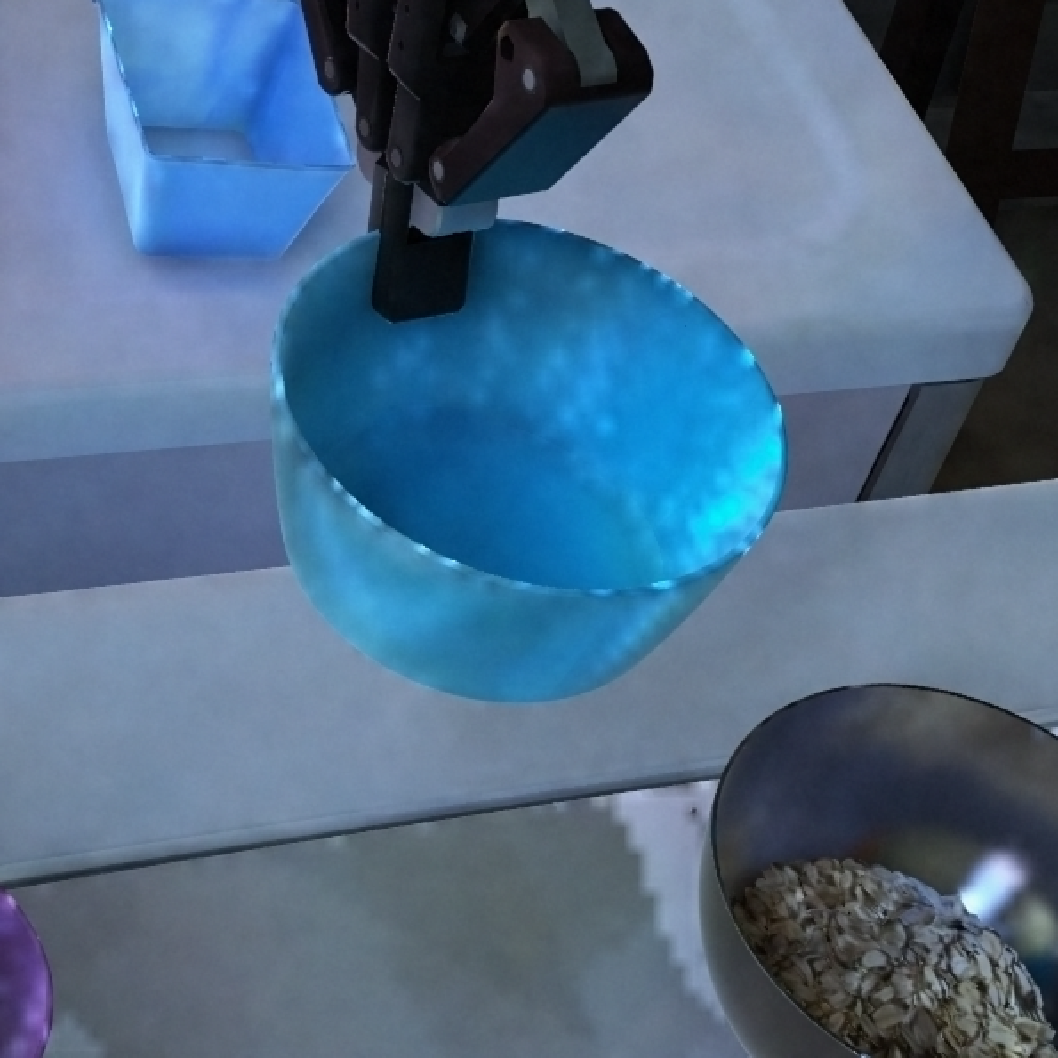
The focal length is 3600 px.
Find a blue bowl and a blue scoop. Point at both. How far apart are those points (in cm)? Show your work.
Blue bowl: pixel (616, 470), depth: about 85.5 cm
Blue scoop: pixel (228, 43), depth: about 102.0 cm
Difference across the image: about 16.2 cm
Depth difference = 102.0 - 85.5 = 16.5 cm
Straight-line distance = sqrt(difference across the image^2 + depth difference^2) = sqrt(16.2^2 + 16.5^2) = 23.1 cm
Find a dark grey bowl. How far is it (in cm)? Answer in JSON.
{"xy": [1035, 863], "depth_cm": 87.6}
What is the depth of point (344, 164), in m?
0.979
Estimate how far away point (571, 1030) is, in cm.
83.4
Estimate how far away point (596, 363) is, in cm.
85.1
